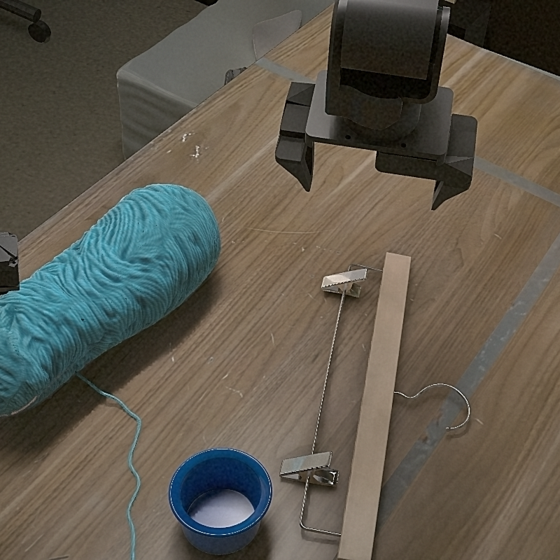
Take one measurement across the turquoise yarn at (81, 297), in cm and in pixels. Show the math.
Actual size ≈ 9.5 cm
Edges: (52, 259), (118, 344)
Apparent size = √((118 − 52)² + (344 − 259)²) = 108 px
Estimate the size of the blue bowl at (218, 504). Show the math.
Actual size ≈ 8.4 cm
Edges: (194, 546), (240, 450)
Apparent size = √((240 − 194)² + (546 − 450)²) = 106 px
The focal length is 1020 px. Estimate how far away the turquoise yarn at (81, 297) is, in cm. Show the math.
Distance from the camera = focal length × actual size ÷ apparent size = 1020 × 9.5 ÷ 108 = 89.7 cm
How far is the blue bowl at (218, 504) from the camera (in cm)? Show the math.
Distance from the camera = focal length × actual size ÷ apparent size = 1020 × 8.4 ÷ 106 = 80.8 cm
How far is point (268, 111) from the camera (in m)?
1.231
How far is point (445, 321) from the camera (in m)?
1.020
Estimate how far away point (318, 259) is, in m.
1.064
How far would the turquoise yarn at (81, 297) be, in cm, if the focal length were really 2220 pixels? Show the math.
Distance from the camera = focal length × actual size ÷ apparent size = 2220 × 9.5 ÷ 108 = 195.3 cm
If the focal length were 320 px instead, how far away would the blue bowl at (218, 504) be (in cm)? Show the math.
Distance from the camera = focal length × actual size ÷ apparent size = 320 × 8.4 ÷ 106 = 25.4 cm
